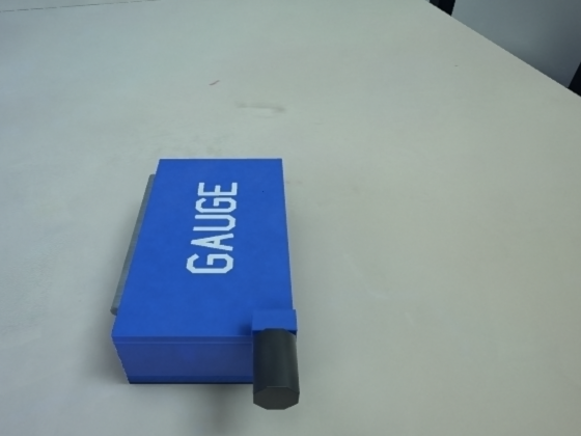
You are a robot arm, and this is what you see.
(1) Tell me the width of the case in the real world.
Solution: ~0.063 m
